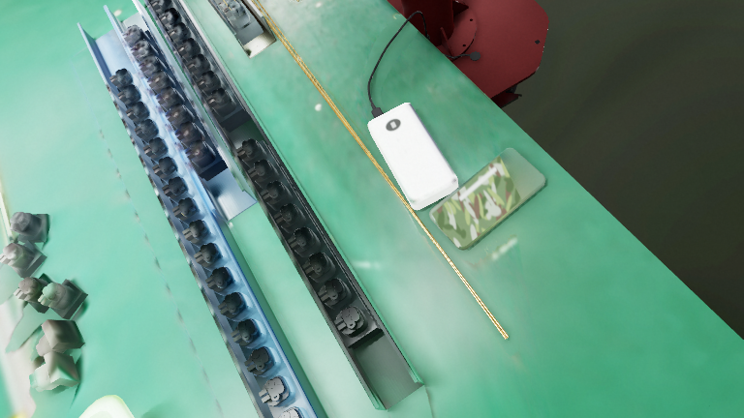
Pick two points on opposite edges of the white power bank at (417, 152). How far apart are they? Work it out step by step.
True size ≈ 7.4 cm
Edge pixels: (390, 168), (435, 142)
Apparent size = √((435 − 390)² + (168 − 142)²) = 52 px
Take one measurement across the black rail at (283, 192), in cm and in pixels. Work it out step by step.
True size ≈ 6.0 cm
Edge pixels: (261, 207), (299, 183)
Apparent size = √((299 − 261)² + (207 − 183)²) = 45 px
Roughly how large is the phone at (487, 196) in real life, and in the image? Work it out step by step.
True size ≈ 15.5 cm
Edge pixels: (443, 233), (529, 162)
Apparent size = √((529 − 443)² + (233 − 162)²) = 112 px
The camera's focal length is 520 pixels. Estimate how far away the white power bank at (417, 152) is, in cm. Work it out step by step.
Distance = focal length × true size / apparent size = 520 × 7.4 / 52 = 74.0 cm
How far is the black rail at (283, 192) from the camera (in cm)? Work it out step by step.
Distance = focal length × true size / apparent size = 520 × 6.0 / 45 = 69.3 cm
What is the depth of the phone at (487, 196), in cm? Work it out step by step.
Distance = focal length × true size / apparent size = 520 × 15.5 / 112 = 72.0 cm
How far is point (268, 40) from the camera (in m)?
0.903
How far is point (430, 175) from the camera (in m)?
0.715
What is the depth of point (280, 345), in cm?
64.7
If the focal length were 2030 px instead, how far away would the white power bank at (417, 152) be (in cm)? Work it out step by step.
Distance = focal length × true size / apparent size = 2030 × 7.4 / 52 = 288.9 cm
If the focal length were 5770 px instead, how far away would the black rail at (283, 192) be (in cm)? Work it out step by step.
Distance = focal length × true size / apparent size = 5770 × 6.0 / 45 = 769.3 cm
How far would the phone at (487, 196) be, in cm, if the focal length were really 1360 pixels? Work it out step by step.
Distance = focal length × true size / apparent size = 1360 × 15.5 / 112 = 188.2 cm
